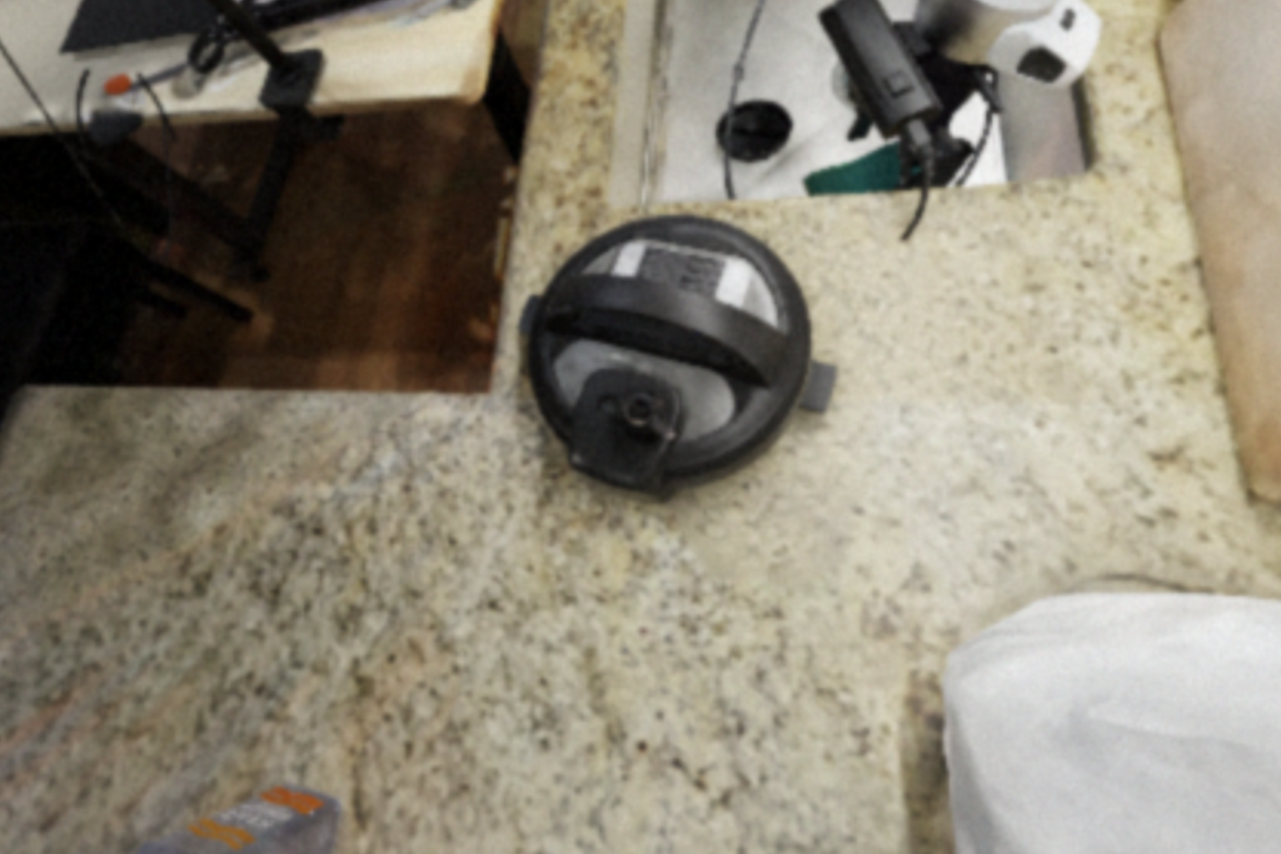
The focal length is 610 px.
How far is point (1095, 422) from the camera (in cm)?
41.3
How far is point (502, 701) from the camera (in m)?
0.451
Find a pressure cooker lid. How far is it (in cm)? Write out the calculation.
Location: (720, 290)
Endpoints: (543, 416), (801, 287)
Apparent size = √((801 − 543)² + (416 − 287)²) = 288 px
True size ≈ 21.6 cm
Distance from the camera = focal length × true size ÷ apparent size = 610 × 21.6 ÷ 288 = 45.8 cm
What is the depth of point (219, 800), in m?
0.480
